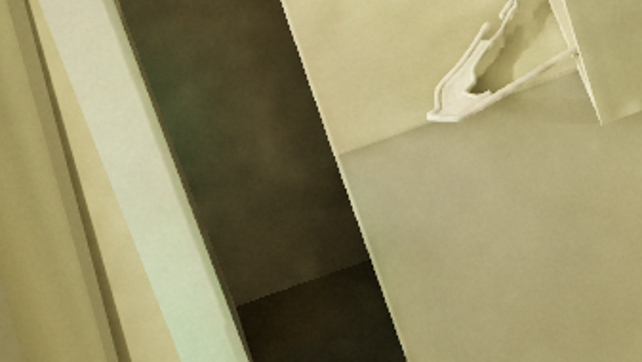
**Report the depth value at point (583, 334). Use m.**
4.43 meters

**How far apart, point to point, are the sliding door near (140, 322) and point (254, 96) in m?**
2.04 meters

**Depth reading at point (616, 208) in m?**
4.35 meters

**Along the viewing direction, how far away is the sliding door near (140, 322) in m?**
3.14 meters

**Camera distance of point (254, 96) in m?**
5.18 meters

**how far between point (340, 235) and point (583, 334)
Use m.**
0.91 meters

